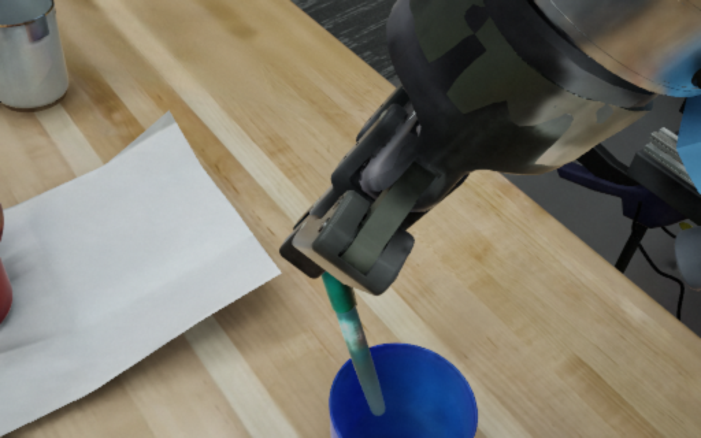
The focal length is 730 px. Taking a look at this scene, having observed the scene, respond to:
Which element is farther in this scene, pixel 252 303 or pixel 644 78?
pixel 252 303

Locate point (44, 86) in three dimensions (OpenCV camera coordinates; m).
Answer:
(-0.285, -0.123, 0.682)

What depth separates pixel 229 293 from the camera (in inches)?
20.05

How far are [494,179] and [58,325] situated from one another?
0.397m

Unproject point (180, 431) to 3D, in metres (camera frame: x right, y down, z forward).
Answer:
(-0.111, 0.139, 0.478)

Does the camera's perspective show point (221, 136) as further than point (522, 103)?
Yes

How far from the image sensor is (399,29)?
8.51 inches

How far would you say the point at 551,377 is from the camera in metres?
0.534

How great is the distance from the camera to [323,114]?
73.5 centimetres

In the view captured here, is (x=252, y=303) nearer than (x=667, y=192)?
Yes

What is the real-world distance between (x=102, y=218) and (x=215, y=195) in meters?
0.094

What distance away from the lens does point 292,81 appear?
0.772m

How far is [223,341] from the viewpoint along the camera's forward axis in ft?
1.742

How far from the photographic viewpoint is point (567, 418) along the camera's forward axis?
0.510m

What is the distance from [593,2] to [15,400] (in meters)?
0.447

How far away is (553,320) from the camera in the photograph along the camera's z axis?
1.874 feet
